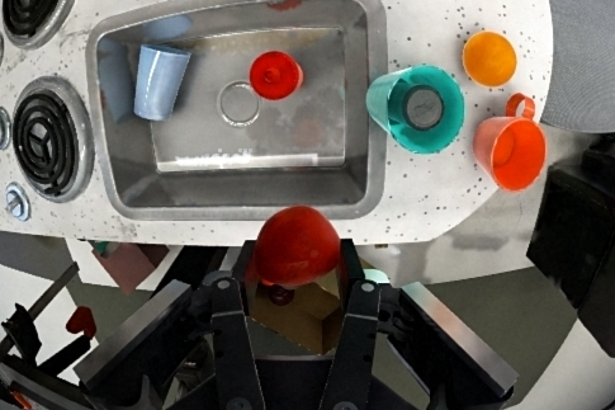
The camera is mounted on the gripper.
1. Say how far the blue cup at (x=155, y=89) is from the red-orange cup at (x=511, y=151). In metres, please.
0.317
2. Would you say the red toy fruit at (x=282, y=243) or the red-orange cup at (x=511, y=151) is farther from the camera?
red-orange cup
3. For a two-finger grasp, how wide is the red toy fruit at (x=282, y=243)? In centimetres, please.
4.0
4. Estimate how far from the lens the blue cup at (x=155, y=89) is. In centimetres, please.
23.2
